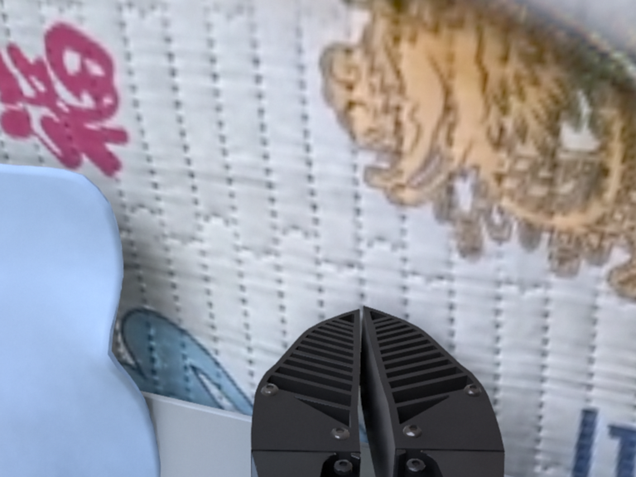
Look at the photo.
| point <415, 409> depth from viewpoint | 162 millimetres |
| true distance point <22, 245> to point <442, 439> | 132 millimetres |
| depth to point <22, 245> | 211 millimetres |
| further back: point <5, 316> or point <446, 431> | point <5, 316> |
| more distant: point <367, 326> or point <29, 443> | point <29, 443> |
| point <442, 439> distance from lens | 150 millimetres |
